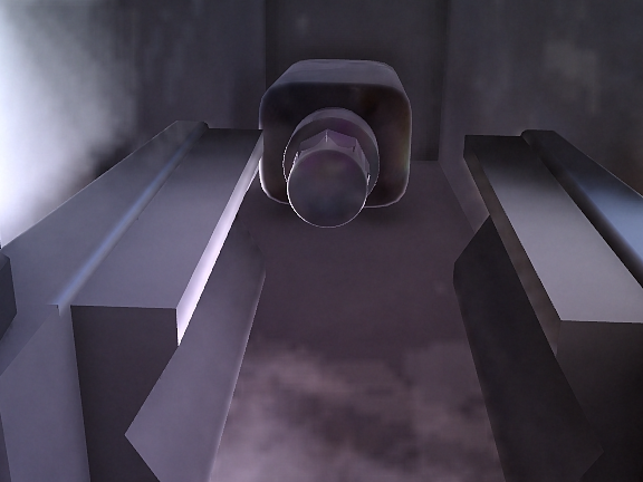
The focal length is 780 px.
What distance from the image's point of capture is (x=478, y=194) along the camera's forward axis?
208 millimetres

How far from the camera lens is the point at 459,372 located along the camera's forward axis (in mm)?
133

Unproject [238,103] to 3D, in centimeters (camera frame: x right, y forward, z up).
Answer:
(-2.4, 22.9, 4.0)

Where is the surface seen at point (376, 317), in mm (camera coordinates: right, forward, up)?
(11, 155, -15)

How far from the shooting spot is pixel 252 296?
0.326ft

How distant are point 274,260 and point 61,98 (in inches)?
4.01

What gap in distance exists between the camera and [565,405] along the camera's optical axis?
0.216 ft

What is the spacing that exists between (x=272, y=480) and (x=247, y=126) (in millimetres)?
163

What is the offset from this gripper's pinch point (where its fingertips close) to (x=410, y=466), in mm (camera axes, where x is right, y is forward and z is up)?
(7, -1, -35)

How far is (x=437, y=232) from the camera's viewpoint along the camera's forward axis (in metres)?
0.21

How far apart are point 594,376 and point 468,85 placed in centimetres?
18.6

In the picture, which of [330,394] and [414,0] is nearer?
[330,394]

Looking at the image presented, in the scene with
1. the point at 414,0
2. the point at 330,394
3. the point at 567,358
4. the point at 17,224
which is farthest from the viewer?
the point at 414,0

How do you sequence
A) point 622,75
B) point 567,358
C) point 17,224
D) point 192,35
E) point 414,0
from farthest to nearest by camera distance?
1. point 414,0
2. point 192,35
3. point 622,75
4. point 17,224
5. point 567,358

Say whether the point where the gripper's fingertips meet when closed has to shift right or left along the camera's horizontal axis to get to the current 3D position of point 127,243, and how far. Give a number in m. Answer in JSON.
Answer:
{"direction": "left", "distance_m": 0.022}

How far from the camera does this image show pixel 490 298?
3.63 inches

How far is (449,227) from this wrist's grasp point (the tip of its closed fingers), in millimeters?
114

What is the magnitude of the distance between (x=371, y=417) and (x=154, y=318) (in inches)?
2.72

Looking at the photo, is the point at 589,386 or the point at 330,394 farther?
the point at 330,394

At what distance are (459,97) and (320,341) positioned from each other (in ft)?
0.43

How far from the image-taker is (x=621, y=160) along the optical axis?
0.325 ft

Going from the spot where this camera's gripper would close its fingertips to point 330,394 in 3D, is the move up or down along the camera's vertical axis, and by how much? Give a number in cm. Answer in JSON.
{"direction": "down", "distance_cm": 2.9}

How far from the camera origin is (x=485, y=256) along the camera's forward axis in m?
0.10

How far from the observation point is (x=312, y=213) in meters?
0.17

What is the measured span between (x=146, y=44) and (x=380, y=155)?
9.8cm

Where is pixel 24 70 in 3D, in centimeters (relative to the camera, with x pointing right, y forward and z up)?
(-3.0, 7.9, 1.7)

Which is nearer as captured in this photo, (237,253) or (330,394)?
(237,253)
